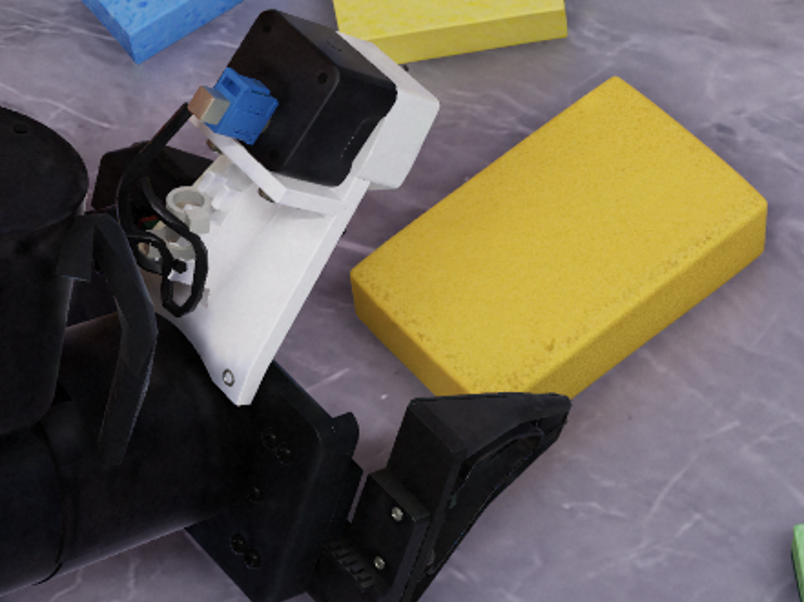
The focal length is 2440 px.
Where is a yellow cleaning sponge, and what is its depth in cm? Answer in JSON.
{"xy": [524, 228], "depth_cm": 73.1}
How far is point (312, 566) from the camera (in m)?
0.643
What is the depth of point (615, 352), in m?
0.726
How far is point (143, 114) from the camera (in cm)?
80.5
